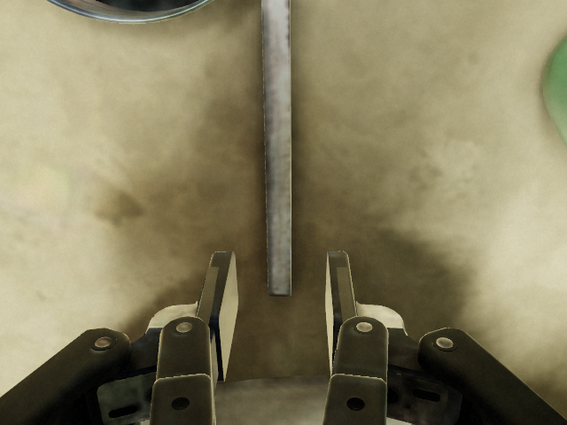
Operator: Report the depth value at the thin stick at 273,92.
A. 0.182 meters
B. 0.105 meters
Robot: A
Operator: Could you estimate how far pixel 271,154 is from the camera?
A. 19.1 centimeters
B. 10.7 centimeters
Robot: A
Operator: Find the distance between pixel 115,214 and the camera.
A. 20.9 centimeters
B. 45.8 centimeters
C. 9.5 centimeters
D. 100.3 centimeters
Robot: A
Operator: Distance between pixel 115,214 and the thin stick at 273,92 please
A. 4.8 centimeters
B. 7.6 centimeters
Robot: B
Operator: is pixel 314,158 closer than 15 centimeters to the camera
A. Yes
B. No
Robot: B
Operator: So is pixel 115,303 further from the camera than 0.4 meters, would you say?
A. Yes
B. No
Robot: B
